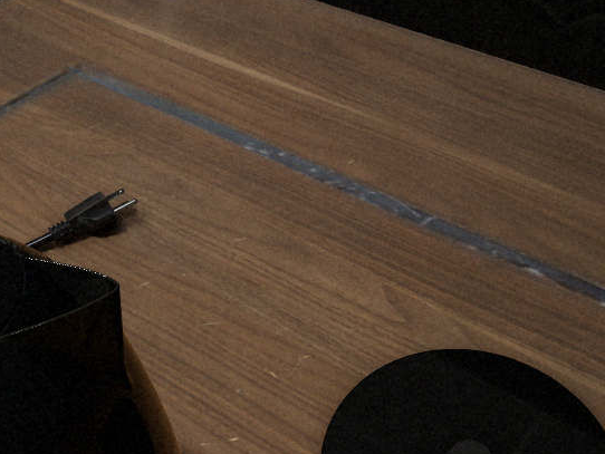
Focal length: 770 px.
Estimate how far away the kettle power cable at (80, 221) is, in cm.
61.6
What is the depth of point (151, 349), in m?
0.529
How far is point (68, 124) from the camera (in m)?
0.740
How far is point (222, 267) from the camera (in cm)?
58.7
